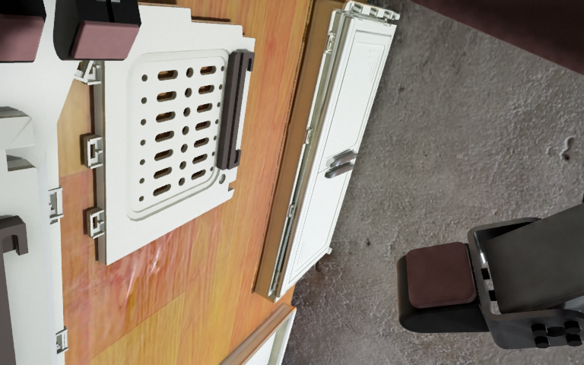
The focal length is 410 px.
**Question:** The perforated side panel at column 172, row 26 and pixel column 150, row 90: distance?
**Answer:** 53 millimeters

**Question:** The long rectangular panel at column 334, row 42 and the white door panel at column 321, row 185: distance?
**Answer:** 223 millimeters

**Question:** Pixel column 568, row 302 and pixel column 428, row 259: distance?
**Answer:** 41 millimeters

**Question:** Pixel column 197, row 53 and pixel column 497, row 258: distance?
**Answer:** 301 millimeters

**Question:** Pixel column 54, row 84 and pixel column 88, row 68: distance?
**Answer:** 24 millimeters

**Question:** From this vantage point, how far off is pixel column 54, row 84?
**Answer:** 218 millimeters

